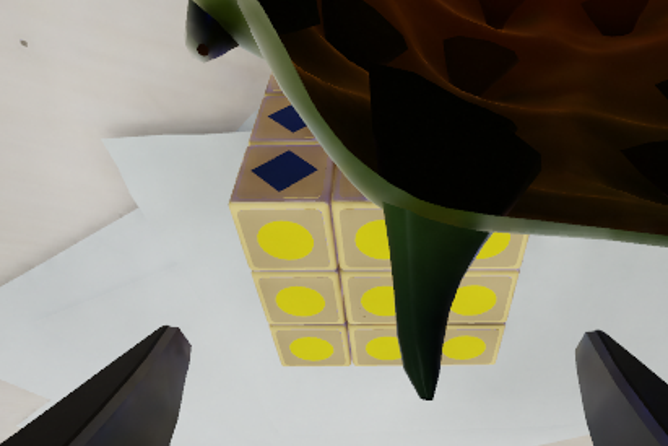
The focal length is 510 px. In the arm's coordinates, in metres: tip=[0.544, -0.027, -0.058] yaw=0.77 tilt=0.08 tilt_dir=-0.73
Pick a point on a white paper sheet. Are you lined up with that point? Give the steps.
White paper sheet: at (155, 303)
Spot straight below the gripper: (389, 309)
Offset right in the image ~ -0.094 m
Offset up in the image ~ -0.076 m
Image right, in the arm's axes = (cos(yaw), sin(yaw)) = (cos(0.77), sin(0.77)) = (0.718, 0.696)
Image up, in the arm's axes = (-sin(yaw), cos(yaw)) = (-0.696, 0.718)
Move = offset right * image right + offset up * image up = -0.094 * (0.718, 0.696) + (-0.076) * (-0.696, 0.718) = (-0.015, -0.120) m
Target = tip + move = (0.544, -0.027) + (-0.015, -0.120) = (0.529, -0.147) m
Distance to move = sqrt((-0.015)**2 + (-0.120)**2) = 0.121 m
Lined up (within 0.02 m)? 0.121 >= 0.02, so no
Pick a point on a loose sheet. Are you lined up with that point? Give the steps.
Loose sheet: at (85, 272)
Spot straight below the gripper: (389, 309)
Offset right in the image ~ -0.115 m
Offset up in the image ~ -0.057 m (measured in the arm's xy plane; from this camera angle, the point appears above the landing spot)
Image right, in the arm's axes = (cos(yaw), sin(yaw)) = (cos(0.77), sin(0.77)) = (0.718, 0.696)
Image up, in the arm's axes = (-sin(yaw), cos(yaw)) = (-0.696, 0.718)
Move = offset right * image right + offset up * image up = -0.115 * (0.718, 0.696) + (-0.057) * (-0.696, 0.718) = (-0.043, -0.121) m
Target = tip + move = (0.544, -0.027) + (-0.043, -0.121) = (0.501, -0.148) m
Distance to move = sqrt((-0.043)**2 + (-0.121)**2) = 0.128 m
Lined up (within 0.02 m)? 0.128 >= 0.02, so no
